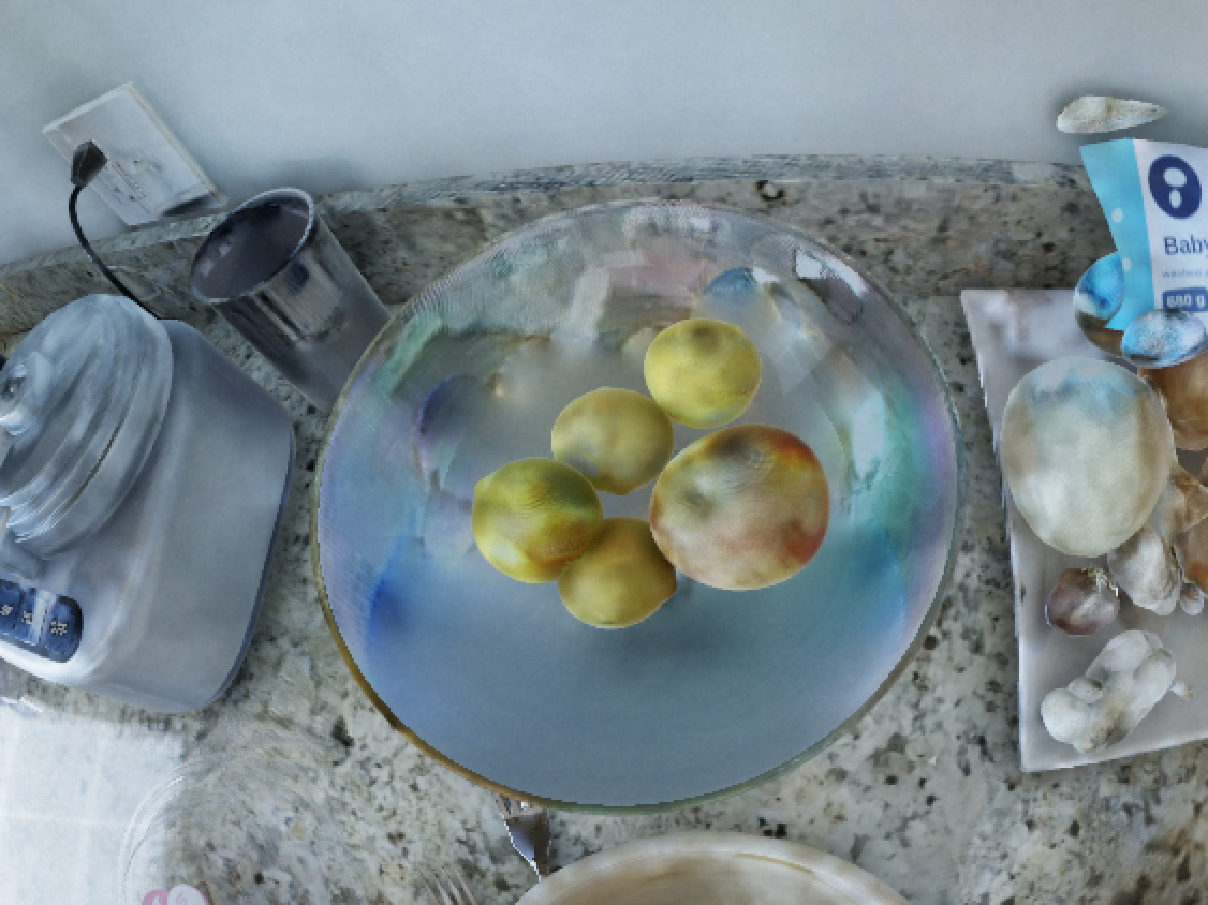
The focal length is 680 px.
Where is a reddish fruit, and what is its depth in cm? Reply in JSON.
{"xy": [767, 515], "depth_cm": 26.4}
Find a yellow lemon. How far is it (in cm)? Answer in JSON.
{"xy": [728, 372], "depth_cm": 30.9}
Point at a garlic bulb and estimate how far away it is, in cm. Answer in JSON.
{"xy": [1076, 708], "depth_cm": 20.6}
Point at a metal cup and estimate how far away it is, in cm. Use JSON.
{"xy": [262, 264], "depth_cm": 43.1}
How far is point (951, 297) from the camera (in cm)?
38.2
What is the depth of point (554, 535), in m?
0.296
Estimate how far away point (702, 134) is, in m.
0.344
